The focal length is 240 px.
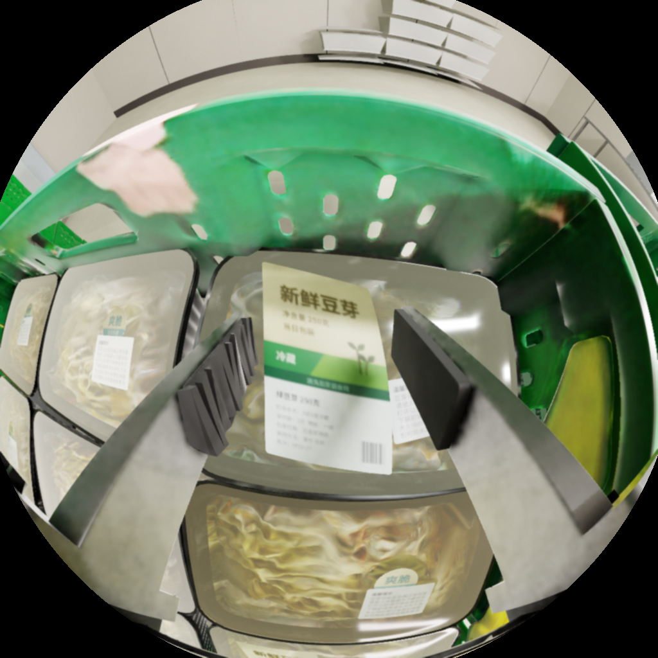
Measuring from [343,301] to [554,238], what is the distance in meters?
0.114

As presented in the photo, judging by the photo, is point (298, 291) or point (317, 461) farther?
point (298, 291)

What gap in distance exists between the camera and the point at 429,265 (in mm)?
132

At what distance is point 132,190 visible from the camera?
7.0 cm

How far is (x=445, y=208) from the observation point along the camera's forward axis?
0.320 ft

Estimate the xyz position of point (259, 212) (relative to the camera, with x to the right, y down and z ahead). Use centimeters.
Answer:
(-3.4, -5.8, 10.7)

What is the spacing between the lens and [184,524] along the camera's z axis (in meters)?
0.084

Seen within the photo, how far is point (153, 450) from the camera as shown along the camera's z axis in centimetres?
2.9

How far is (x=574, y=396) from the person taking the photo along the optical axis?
65 mm

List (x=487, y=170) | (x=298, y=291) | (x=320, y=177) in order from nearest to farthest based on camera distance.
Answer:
(x=487, y=170) → (x=320, y=177) → (x=298, y=291)

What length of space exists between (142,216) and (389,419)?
154mm

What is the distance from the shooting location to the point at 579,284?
6.2 cm

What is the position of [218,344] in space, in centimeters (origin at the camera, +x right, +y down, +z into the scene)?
(-3.0, 0.4, 6.1)

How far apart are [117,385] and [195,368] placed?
107mm

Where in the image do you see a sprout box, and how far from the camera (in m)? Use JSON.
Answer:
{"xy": [58, 278], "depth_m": 0.125}

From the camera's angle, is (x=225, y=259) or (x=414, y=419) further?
(x=225, y=259)

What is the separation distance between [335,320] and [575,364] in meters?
0.116

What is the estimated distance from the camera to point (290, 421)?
94 millimetres
